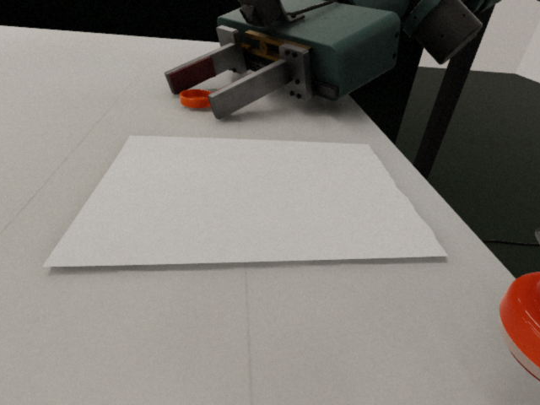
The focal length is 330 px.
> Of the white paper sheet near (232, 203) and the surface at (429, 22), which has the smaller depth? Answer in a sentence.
I'd say the white paper sheet near (232, 203).
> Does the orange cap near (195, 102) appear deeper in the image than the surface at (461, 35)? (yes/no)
no
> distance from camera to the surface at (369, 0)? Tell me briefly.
Depth: 0.304 m.
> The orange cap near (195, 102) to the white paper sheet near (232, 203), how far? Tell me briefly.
Looks like 0.128 m.
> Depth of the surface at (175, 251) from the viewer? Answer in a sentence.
That's 0.123 m.
